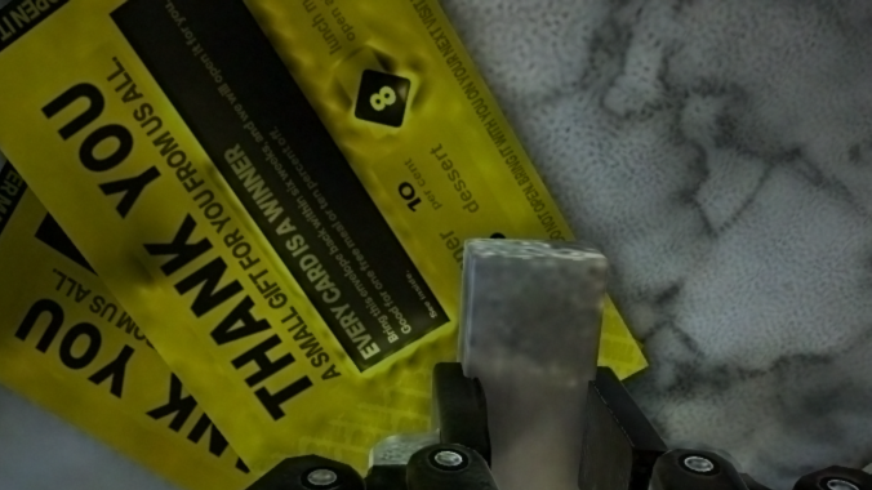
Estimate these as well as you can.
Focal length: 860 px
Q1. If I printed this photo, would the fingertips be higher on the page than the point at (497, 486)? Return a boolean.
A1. true

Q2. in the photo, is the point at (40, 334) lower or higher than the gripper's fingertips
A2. higher

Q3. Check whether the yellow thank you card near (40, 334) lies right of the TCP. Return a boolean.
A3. false

